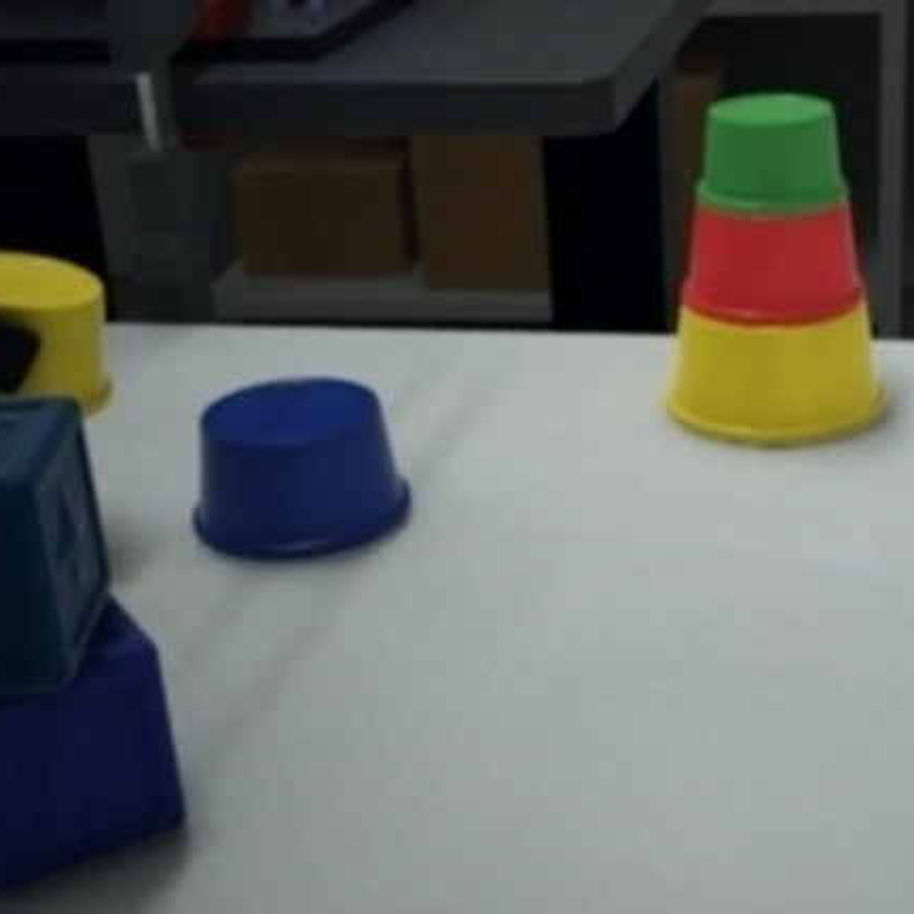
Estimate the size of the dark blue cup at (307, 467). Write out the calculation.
Physical size ≈ 6.6 cm
Opposite edges: (198, 475), (395, 462)
Apparent size = √((395 − 198)² + (475 − 462)²) = 197 px
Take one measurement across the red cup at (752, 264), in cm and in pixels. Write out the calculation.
Physical size ≈ 6.1 cm
Opposite edges: (692, 266), (854, 262)
Apparent size = √((854 − 692)² + (266 − 262)²) = 162 px
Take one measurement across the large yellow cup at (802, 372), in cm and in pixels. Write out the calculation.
Physical size ≈ 7.8 cm
Opposite edges: (673, 376), (875, 371)
Apparent size = √((875 − 673)² + (376 − 371)²) = 202 px
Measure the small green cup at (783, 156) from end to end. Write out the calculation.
Physical size ≈ 4.9 cm
Opposite edges: (704, 156), (837, 156)
Apparent size = 837 − 704 = 133 px
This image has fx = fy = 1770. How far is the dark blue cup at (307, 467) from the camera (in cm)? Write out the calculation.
Distance from the camera = focal length × physical size / apparent size = 1770 × 6.6 / 197 = 59.3 cm
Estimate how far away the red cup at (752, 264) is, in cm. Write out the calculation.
Distance from the camera = focal length × physical size / apparent size = 1770 × 6.1 / 162 = 66.6 cm
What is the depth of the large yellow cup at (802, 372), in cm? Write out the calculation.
Distance from the camera = focal length × physical size / apparent size = 1770 × 7.8 / 202 = 68.3 cm
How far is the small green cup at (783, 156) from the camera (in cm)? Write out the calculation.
Distance from the camera = focal length × physical size / apparent size = 1770 × 4.9 / 133 = 65.2 cm
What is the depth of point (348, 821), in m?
0.455
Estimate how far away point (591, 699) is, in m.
0.505
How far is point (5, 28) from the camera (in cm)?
89.1
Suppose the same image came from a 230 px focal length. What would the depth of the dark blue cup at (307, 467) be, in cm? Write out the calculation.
Distance from the camera = focal length × physical size / apparent size = 230 × 6.6 / 197 = 7.7 cm
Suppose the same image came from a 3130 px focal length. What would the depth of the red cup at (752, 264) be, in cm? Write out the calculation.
Distance from the camera = focal length × physical size / apparent size = 3130 × 6.1 / 162 = 117.9 cm
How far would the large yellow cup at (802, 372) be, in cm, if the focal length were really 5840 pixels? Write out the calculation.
Distance from the camera = focal length × physical size / apparent size = 5840 × 7.8 / 202 = 225.5 cm
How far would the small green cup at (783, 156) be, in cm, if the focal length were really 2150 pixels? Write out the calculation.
Distance from the camera = focal length × physical size / apparent size = 2150 × 4.9 / 133 = 79.2 cm
